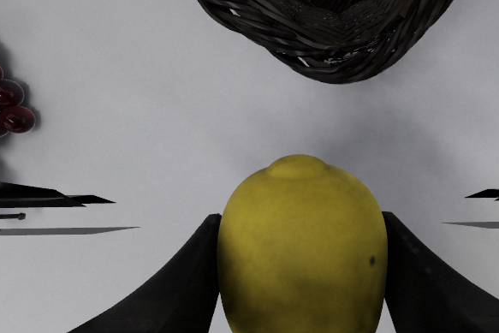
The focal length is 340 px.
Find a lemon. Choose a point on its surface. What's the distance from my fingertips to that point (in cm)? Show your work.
Where the fingertips would meet: at (300, 228), depth ≈ 13.7 cm
Lemon: at (329, 272), depth ≈ 9.8 cm
Ahead = object depth − fingertip depth = 9.8 − 13.7 = -3.9 cm
Right of the fingertips ≈ 0.7 cm
Down from the fingertips ≈ 0.5 cm
Total distance = √(ahead² + right² + down²) = √((-3.9)² + 0.7² + 0.5²) = 4.0 cm
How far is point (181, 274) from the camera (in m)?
0.096
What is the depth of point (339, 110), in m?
0.228
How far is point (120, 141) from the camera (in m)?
0.244
